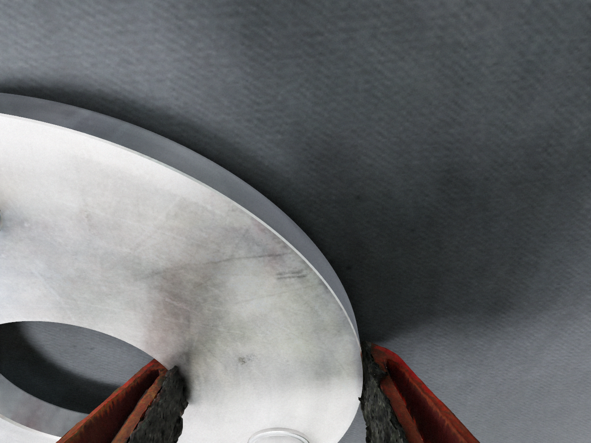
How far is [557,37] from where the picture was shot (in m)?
0.062

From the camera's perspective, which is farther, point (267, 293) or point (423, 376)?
point (423, 376)

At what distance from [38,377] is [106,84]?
0.330 feet

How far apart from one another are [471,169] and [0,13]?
8.9 centimetres

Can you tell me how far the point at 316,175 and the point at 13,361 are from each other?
10.9 cm

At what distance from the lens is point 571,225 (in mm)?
83

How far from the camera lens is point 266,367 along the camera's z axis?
0.268 ft

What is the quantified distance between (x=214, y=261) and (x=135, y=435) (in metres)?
0.032

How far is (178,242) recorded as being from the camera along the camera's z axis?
0.062 metres

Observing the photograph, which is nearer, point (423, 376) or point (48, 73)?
point (48, 73)

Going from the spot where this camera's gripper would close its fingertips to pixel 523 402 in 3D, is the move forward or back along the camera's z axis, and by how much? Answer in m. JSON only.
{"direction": "forward", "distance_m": 0.031}

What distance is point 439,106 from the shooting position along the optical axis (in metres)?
0.068

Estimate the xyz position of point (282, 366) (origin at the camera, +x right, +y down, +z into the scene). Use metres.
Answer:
(-0.003, 0.032, 0.082)

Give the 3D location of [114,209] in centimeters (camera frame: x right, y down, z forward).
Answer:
(-2.9, -0.2, 5.8)

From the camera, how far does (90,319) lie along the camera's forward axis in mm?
73

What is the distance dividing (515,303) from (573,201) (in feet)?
0.103

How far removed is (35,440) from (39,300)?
0.059 metres

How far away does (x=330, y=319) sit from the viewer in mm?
73

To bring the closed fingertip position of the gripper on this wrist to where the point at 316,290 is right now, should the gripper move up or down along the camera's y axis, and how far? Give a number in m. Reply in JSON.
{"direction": "up", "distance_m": 0.028}

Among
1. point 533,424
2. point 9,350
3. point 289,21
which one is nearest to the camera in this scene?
point 289,21

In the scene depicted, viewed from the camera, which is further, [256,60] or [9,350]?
[9,350]

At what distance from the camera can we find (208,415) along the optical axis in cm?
9.3

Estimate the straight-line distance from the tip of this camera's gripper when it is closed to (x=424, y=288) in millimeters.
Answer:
46

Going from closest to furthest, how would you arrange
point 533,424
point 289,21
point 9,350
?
1. point 289,21
2. point 9,350
3. point 533,424

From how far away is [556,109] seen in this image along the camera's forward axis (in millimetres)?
69

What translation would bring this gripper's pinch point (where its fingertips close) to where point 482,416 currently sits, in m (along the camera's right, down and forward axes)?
(0.072, 0.028, 0.036)

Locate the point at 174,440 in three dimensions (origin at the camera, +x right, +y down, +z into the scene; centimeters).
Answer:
(-2.6, 4.7, 7.9)
